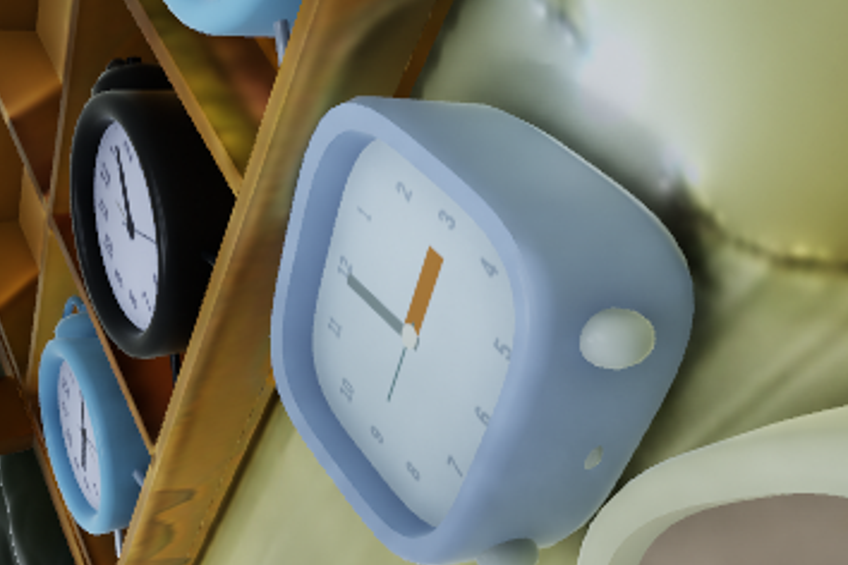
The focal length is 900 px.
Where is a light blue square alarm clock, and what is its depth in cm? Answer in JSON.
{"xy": [506, 348], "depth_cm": 17.2}
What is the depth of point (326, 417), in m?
0.229
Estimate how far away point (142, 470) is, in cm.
36.7
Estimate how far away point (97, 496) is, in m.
0.396
